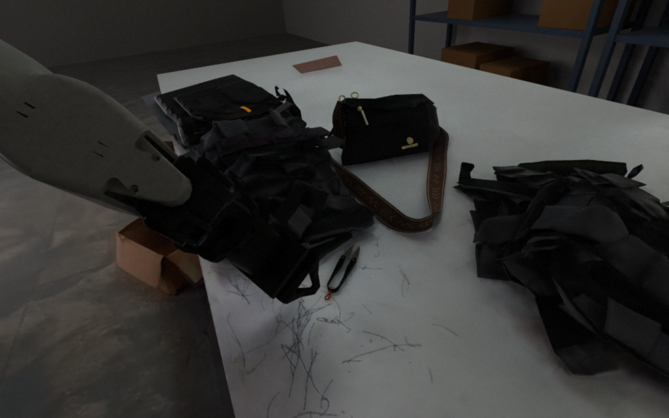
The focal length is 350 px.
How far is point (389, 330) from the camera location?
17.72 inches

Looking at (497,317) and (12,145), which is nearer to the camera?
(12,145)

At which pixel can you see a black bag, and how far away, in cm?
[381, 131], 81.0 cm

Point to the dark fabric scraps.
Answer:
[498, 243]

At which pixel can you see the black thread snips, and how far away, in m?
(336, 268), 0.539 m

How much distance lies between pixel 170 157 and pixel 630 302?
0.55 m

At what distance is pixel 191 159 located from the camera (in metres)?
0.32

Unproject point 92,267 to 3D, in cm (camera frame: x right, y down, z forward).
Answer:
(-120.4, 29.1, 172.3)

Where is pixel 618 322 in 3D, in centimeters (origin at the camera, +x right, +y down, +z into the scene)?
(29.8, 12.0, 36.3)

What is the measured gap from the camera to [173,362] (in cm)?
125.8

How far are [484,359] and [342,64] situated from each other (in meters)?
1.63

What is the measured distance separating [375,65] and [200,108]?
3.182ft

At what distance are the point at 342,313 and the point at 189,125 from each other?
79.0 centimetres

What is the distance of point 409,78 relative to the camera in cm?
144.6

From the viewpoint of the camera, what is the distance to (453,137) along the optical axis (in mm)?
927

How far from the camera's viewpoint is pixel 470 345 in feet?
1.39

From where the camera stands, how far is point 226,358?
0.43m

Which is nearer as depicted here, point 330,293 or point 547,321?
point 547,321

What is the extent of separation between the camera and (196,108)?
1.03m

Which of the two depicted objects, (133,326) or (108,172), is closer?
(108,172)
